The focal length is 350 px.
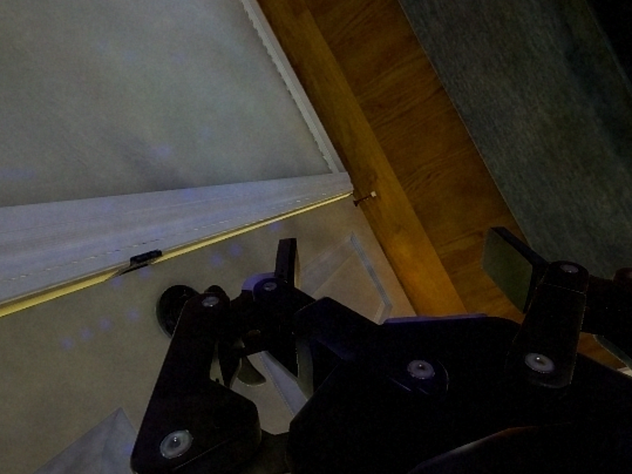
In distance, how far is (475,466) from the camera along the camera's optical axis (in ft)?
0.127

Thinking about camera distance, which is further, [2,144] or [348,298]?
[348,298]

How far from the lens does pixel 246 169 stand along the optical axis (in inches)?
25.08

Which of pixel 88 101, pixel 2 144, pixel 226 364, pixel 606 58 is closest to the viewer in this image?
pixel 226 364

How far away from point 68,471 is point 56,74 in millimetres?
375

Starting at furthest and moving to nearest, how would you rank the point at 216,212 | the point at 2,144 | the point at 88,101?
1. the point at 216,212
2. the point at 88,101
3. the point at 2,144

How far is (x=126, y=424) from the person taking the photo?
281 mm

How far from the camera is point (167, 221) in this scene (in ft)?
1.331

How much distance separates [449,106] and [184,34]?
2.491 ft

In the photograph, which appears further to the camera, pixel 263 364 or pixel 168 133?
pixel 168 133

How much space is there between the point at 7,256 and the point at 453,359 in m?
0.312

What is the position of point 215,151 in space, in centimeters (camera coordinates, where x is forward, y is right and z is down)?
(57.5, -16.2, -13.7)

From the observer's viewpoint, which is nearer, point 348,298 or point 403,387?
point 403,387

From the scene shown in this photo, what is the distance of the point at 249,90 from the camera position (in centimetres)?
81.6

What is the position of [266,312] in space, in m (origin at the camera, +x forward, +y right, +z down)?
(0.111, -0.016, 0.024)

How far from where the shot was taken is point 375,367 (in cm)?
7.5

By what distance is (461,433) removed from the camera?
6.6 centimetres

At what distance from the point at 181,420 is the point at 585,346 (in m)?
1.358

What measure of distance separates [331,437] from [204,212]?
0.434 meters

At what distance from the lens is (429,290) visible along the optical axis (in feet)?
3.905

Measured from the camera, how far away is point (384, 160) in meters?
1.157

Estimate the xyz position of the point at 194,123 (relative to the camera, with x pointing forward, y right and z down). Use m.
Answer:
(0.561, -0.190, -0.177)

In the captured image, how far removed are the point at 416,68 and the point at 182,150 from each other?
2.791ft
